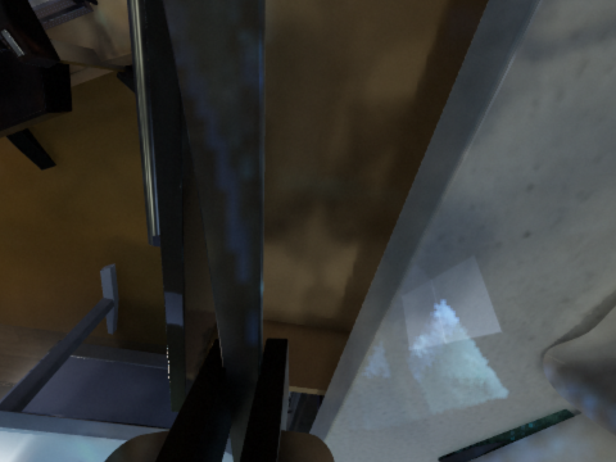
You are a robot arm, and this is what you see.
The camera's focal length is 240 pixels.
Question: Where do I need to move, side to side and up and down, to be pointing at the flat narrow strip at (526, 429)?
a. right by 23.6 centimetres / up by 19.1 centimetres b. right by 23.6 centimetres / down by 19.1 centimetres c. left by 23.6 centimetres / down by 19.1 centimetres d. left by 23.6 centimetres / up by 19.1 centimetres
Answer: b.

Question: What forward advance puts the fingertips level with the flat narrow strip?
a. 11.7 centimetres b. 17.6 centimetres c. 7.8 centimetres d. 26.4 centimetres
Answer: a.

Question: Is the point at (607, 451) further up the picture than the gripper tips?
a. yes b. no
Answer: b.

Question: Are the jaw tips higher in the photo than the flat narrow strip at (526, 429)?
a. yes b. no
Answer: a.

